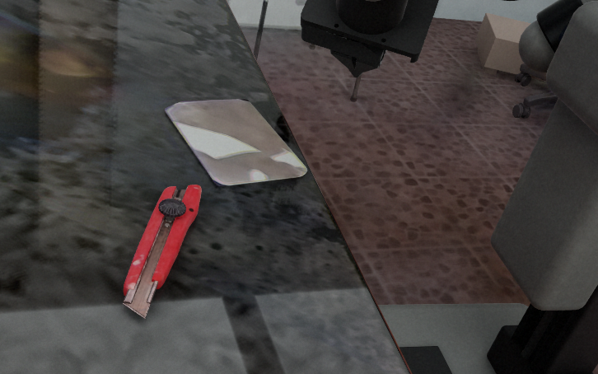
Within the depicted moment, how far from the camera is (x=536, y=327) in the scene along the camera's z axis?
1.210m

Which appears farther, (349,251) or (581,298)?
(581,298)

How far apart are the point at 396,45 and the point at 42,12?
497 mm

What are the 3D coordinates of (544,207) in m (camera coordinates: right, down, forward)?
(0.351, 0.029, 1.025)

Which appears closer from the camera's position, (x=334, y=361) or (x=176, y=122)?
(x=334, y=361)

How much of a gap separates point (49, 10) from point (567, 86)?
0.669 metres

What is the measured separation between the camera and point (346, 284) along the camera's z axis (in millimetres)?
571

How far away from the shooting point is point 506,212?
111.2 cm

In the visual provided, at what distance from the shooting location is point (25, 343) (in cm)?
45.2

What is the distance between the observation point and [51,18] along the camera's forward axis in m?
0.857

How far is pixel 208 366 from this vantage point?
47.0 centimetres

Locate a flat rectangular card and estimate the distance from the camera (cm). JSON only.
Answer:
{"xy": [212, 124], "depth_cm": 72.9}

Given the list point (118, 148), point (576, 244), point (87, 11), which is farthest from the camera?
point (576, 244)

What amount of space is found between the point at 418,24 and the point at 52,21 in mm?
479

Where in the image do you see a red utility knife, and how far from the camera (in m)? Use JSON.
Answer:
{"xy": [156, 247], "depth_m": 0.544}

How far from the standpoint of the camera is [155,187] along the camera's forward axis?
2.042ft

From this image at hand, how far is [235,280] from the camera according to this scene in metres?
0.546

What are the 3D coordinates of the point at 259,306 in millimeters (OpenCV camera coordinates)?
(-30, 89, 528)

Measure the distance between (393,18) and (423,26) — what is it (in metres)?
0.032
